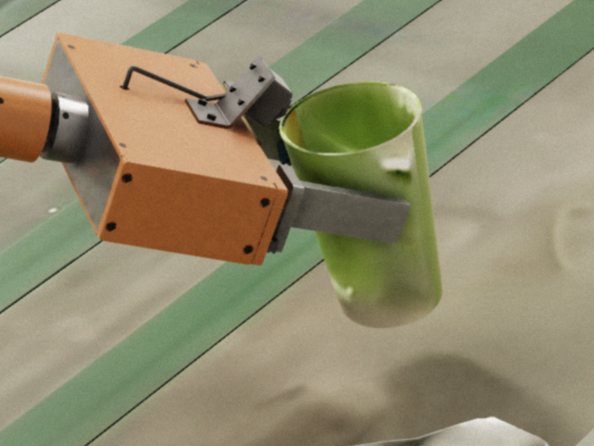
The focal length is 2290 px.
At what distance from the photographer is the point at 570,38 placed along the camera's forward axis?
157.8 cm

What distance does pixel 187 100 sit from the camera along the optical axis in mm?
1191

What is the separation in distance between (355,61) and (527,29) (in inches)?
4.82

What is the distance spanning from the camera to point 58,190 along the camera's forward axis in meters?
1.521

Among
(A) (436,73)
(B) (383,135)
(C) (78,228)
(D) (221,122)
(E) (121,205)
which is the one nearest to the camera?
(E) (121,205)

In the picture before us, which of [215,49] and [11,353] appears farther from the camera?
[215,49]

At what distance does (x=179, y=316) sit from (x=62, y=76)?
218mm

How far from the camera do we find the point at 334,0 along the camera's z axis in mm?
1690

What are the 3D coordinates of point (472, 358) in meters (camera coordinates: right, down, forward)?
(0.099, 0.076, 1.286)

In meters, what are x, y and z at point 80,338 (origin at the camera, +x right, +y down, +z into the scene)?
(-0.129, 0.069, 1.369)

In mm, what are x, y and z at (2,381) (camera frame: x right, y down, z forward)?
(-173, 93, 1345)

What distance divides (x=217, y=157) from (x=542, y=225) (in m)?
0.315

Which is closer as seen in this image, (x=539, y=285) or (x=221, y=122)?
(x=221, y=122)

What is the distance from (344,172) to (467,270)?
0.643 feet

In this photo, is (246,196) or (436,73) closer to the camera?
(246,196)

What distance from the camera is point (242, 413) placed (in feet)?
4.195

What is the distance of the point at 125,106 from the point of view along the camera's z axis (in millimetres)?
1160

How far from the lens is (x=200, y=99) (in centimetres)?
119.1

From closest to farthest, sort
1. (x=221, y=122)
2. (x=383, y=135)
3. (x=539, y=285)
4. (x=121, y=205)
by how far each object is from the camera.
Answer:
(x=121, y=205) < (x=221, y=122) < (x=383, y=135) < (x=539, y=285)

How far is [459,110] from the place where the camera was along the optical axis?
4.989 feet

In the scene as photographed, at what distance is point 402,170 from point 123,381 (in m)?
0.231

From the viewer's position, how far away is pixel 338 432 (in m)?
1.249

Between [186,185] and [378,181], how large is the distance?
12.7 centimetres
